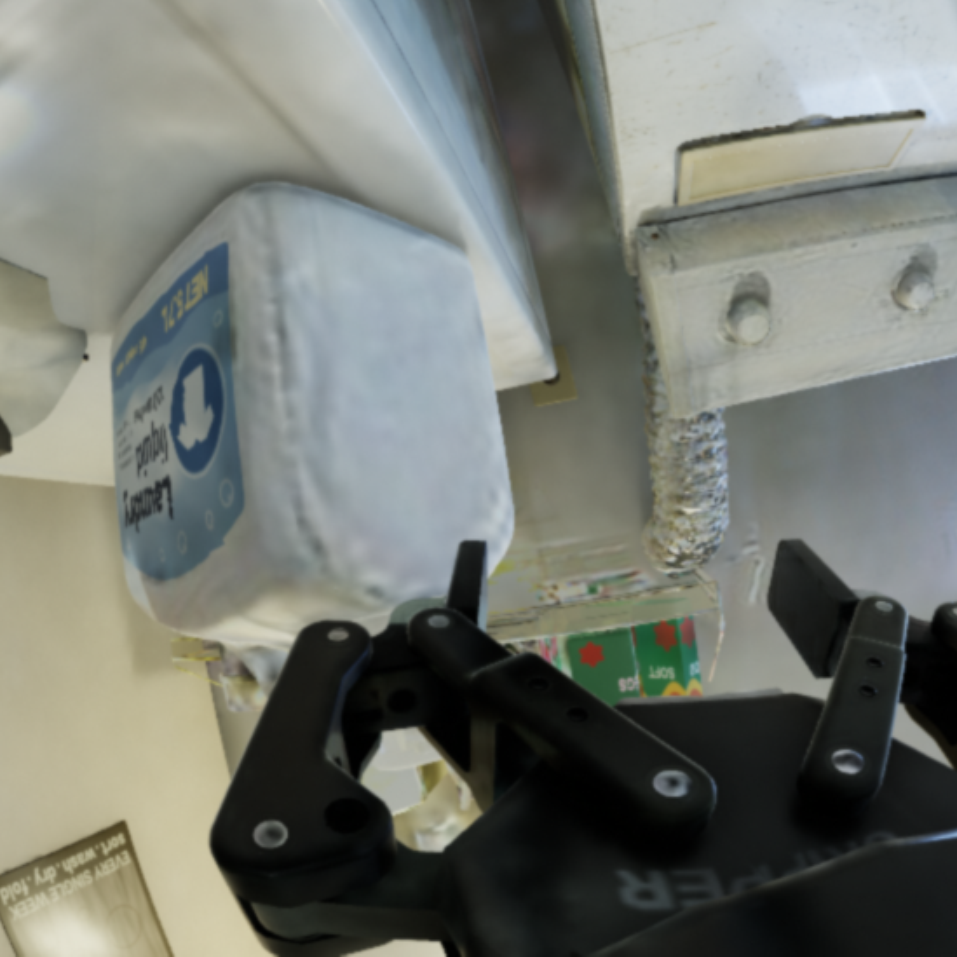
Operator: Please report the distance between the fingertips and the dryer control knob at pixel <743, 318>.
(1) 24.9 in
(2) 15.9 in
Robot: 2
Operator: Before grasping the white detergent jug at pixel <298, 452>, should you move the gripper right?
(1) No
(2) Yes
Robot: 1
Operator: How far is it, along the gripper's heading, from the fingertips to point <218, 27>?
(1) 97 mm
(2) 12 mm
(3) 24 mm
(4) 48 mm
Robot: 3
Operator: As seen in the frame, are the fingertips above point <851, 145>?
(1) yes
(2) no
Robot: 2
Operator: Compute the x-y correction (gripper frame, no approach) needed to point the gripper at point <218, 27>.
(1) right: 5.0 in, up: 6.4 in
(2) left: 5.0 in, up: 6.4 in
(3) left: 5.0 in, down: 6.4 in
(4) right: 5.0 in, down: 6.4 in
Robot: 2
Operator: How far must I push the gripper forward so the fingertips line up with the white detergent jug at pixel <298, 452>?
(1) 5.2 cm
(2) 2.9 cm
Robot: 1
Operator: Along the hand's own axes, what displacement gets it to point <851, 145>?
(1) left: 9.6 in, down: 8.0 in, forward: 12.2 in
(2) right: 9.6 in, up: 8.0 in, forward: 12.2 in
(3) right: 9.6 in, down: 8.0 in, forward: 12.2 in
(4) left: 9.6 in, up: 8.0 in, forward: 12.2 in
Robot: 2
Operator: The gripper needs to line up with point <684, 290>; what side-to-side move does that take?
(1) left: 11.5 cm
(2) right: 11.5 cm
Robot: 2
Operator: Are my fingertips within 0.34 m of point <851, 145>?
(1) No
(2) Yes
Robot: 1
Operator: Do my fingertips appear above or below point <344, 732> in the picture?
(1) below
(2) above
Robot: 2
